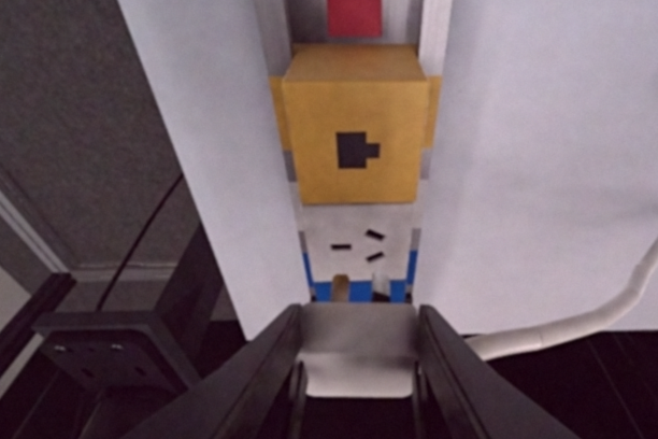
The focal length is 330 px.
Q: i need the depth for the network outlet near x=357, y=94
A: The depth is 3.9 in.
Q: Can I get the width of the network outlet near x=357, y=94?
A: I'd estimate 1.7 in.
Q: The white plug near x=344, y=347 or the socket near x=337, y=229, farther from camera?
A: The more distant is the socket.
